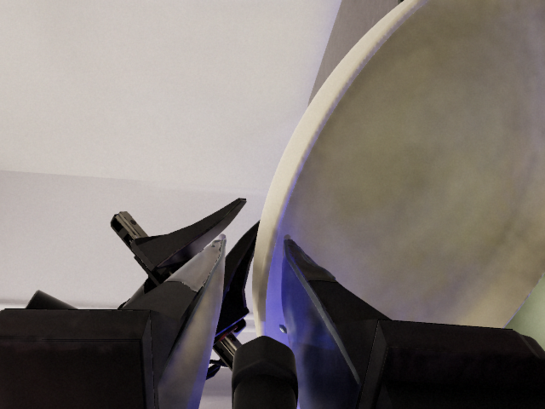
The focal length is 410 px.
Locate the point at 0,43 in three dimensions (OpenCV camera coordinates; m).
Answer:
(-0.661, -0.392, 0.987)

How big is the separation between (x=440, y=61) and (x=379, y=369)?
0.131 metres

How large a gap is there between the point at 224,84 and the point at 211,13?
0.816 feet

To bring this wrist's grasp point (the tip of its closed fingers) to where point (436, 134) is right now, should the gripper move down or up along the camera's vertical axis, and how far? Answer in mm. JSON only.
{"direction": "up", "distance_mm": 46}

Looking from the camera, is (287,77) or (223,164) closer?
(287,77)

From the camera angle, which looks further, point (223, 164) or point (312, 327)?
point (223, 164)

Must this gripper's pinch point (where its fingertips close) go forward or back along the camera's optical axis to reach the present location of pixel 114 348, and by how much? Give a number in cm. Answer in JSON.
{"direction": "back", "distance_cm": 8.4}

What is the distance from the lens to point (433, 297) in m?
0.223

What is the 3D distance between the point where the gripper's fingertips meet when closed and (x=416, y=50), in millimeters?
92

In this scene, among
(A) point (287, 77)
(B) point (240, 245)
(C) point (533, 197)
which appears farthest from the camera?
(A) point (287, 77)

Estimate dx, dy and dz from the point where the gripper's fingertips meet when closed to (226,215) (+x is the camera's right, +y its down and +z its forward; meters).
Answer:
(-0.025, -0.009, 0.145)

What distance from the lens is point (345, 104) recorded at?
136 mm

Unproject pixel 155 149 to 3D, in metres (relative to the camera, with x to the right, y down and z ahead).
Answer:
(-0.428, -0.201, 1.484)

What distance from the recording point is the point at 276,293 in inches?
6.02

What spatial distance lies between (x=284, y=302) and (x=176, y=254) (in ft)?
0.569

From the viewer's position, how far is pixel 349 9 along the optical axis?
75.7 centimetres

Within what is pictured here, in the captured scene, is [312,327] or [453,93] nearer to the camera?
[312,327]

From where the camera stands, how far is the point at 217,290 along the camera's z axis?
11.6 centimetres

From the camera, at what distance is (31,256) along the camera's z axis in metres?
1.601

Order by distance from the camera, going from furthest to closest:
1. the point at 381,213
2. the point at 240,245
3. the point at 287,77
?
the point at 287,77 → the point at 240,245 → the point at 381,213

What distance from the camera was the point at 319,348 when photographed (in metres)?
0.090

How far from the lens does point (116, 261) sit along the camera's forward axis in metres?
1.631

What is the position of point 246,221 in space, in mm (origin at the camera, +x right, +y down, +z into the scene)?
(-112, 72, 1748)

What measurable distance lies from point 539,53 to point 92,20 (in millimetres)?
964

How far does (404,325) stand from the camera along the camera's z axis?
0.060m

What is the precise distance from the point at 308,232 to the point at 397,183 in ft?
0.149

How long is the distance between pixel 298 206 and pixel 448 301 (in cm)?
13.6
